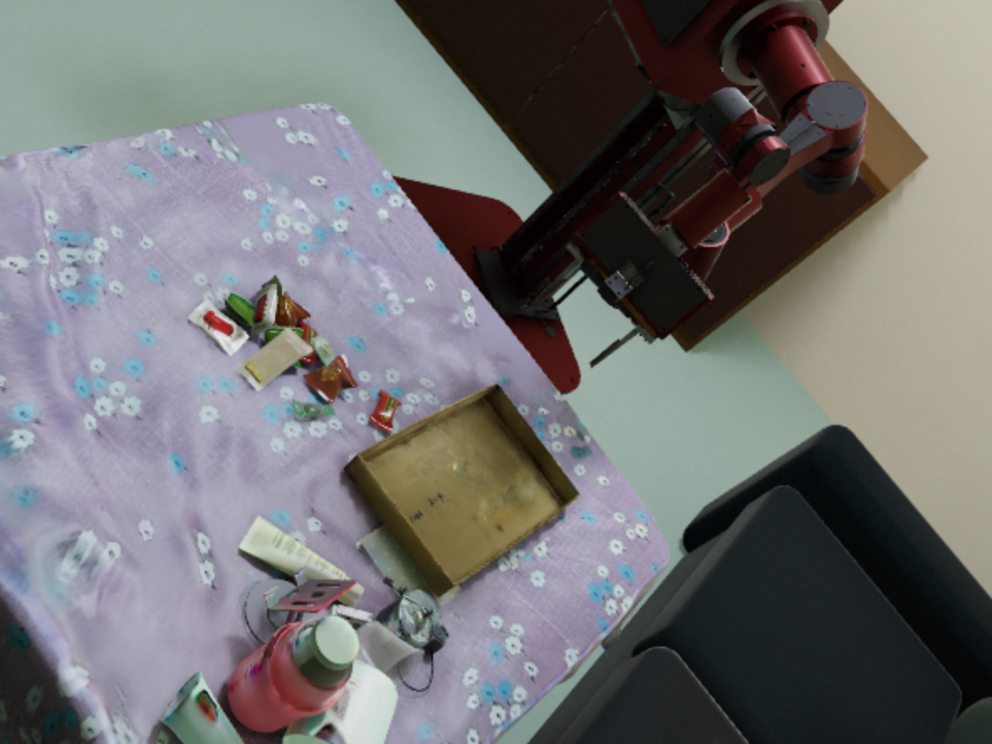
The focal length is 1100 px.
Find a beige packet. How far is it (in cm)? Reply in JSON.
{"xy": [279, 350], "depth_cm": 140.8}
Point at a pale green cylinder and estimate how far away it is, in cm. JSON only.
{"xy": [215, 736], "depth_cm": 106.0}
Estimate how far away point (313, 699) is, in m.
1.067
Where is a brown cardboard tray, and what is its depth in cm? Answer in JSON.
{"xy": [472, 489], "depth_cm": 150.2}
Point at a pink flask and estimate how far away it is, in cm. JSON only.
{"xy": [277, 665], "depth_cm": 107.0}
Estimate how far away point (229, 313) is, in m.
1.416
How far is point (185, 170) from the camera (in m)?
1.523
